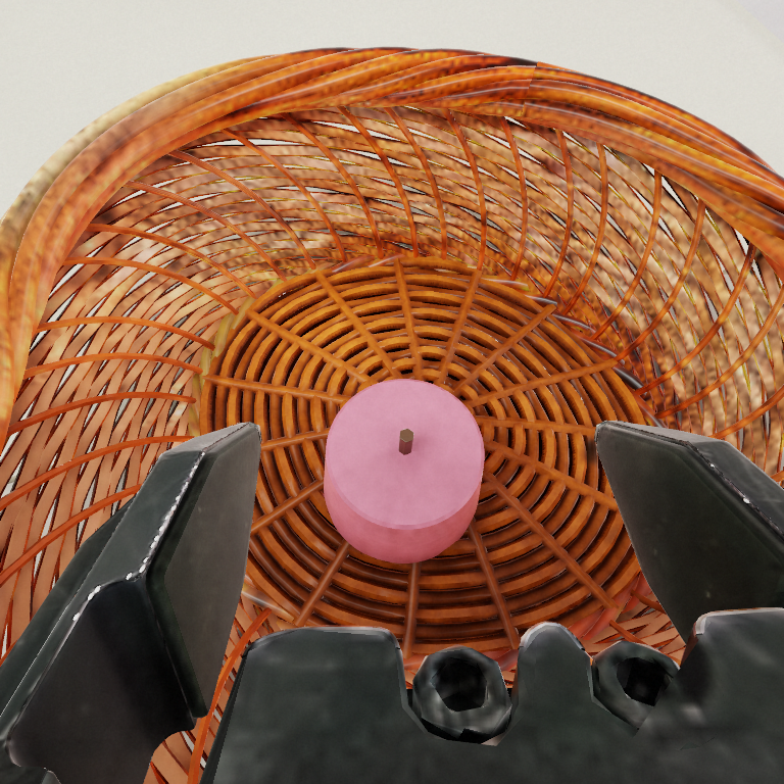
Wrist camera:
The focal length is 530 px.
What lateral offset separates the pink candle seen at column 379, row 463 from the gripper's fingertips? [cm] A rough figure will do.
Left: 1 cm.
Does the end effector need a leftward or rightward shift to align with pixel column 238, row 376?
Left.
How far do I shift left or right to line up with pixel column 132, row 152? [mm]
Left: 94 mm.
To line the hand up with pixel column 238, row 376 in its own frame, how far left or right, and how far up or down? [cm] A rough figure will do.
Left: 7 cm, down: 4 cm.
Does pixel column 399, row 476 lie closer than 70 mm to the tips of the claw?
Yep.
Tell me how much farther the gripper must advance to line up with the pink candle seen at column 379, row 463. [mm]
36 mm.
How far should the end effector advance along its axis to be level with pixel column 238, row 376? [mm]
102 mm.
